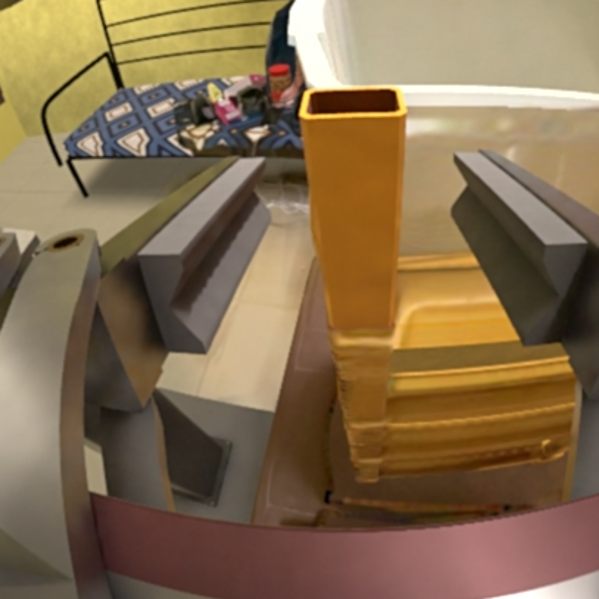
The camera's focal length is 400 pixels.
The yellow post located at (339, 155) sits 0.123 meters from the camera.
The camera is separated from pixel (114, 471) by 0.050 meters.
Along the camera's viewing axis, pixel (328, 149) is 0.122 meters out.
Between pixel (389, 256) and pixel (359, 370), the one that lies farther from the camera is pixel (359, 370).
Between pixel (518, 308) and pixel (208, 549), the one that lies farther from the camera is pixel (518, 308).
The camera is separated from pixel (445, 147) by 0.160 meters.
Measured in 3D, the distance from pixel (114, 471) to the yellow post located at (339, 155) is 0.110 meters.
